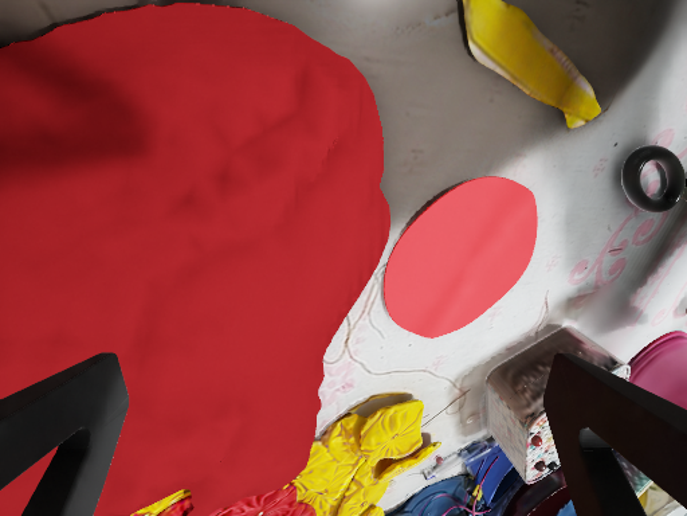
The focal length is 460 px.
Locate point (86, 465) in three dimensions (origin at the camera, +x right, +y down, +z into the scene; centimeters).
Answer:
(-4.6, 3.7, 8.4)

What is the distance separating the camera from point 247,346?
19.6 centimetres

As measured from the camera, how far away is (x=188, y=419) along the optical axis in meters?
0.20

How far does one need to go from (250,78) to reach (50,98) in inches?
2.18

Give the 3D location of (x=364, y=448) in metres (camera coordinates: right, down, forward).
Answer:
(0.013, 0.115, 0.281)

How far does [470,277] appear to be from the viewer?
25.8 centimetres

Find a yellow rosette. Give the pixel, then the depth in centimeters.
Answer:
(417, 460), 31.0 centimeters

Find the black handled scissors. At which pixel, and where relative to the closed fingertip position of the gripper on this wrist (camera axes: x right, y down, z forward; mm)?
(632,179), offset (164, -69, 163)

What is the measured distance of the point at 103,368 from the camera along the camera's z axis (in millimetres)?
90

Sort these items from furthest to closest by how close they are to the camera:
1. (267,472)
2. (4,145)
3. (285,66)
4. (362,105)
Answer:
(267,472)
(362,105)
(285,66)
(4,145)

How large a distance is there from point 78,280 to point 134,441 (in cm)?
8.1

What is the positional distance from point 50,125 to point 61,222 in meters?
0.03

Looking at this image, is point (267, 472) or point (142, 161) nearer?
point (142, 161)

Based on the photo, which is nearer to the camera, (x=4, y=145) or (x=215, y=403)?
(x=4, y=145)

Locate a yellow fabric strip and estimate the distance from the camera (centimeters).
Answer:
(562, 88), 21.6 centimeters

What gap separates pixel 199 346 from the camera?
18.6cm

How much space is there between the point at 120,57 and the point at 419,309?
0.19 metres

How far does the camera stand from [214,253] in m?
0.17

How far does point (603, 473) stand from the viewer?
0.08 m

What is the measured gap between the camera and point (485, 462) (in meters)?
0.40
